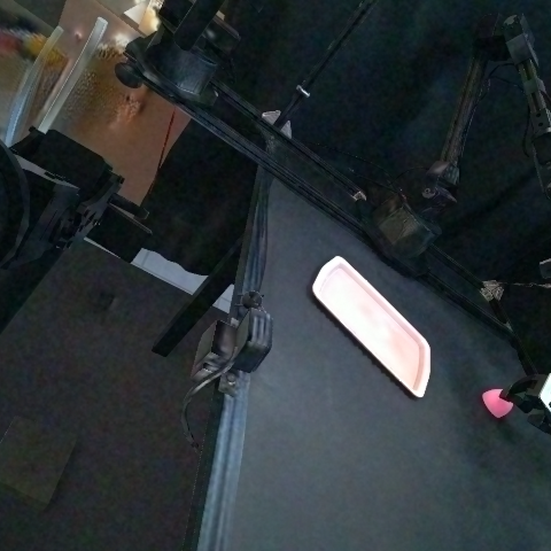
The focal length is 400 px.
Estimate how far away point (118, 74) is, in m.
0.620
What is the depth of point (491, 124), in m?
0.951
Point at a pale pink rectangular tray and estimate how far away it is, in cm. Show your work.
Pixel: (385, 323)
Endpoints: (321, 269), (429, 377)
Size in pixels = √((429 - 321)² + (377 - 269)²) = 153 px
Actual size ≈ 22.6 cm
Distance = focal length × actual size / size in pixels = 400 × 22.6 / 153 = 59.1 cm
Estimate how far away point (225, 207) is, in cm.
104.4
